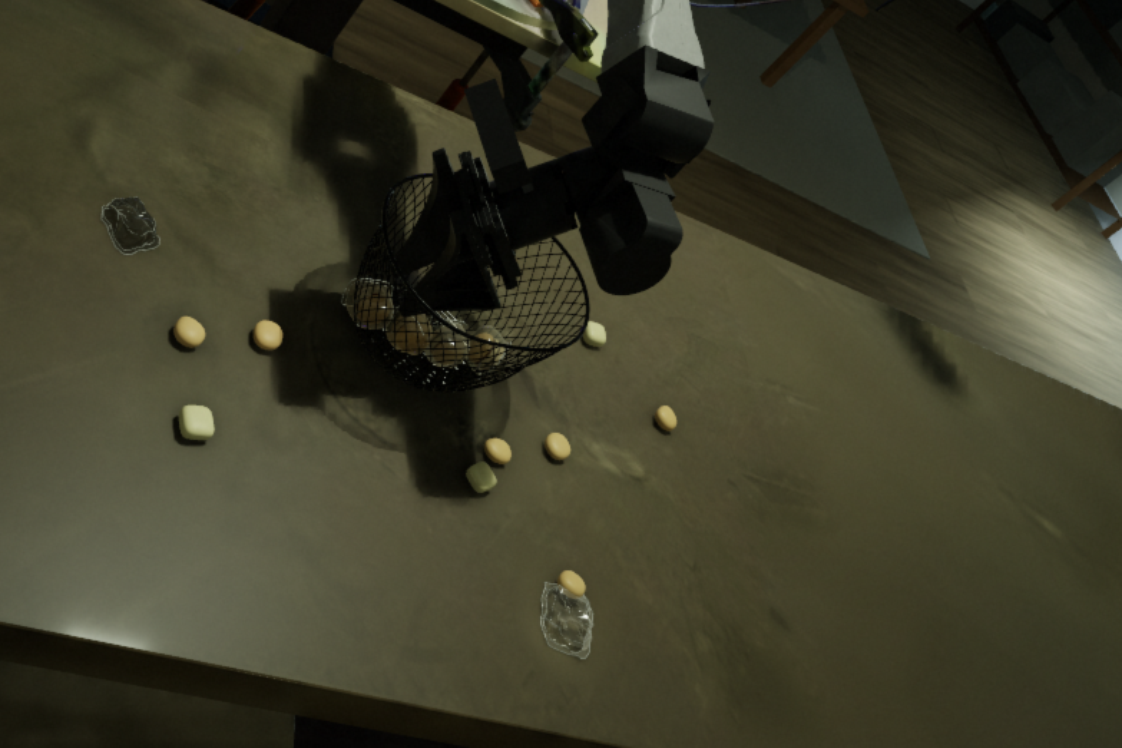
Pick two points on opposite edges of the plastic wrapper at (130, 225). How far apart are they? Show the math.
Real size ≈ 4.4 cm
Edges: (118, 198), (142, 250)
Size in pixels = √((142 - 118)² + (250 - 198)²) = 57 px
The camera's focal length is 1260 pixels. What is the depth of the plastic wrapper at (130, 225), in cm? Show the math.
Distance = focal length × real size / size in pixels = 1260 × 4.4 / 57 = 97.3 cm
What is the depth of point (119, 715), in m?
1.021
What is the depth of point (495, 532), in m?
0.975
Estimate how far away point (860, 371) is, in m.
1.455
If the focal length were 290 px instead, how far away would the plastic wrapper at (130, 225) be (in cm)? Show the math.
Distance = focal length × real size / size in pixels = 290 × 4.4 / 57 = 22.4 cm
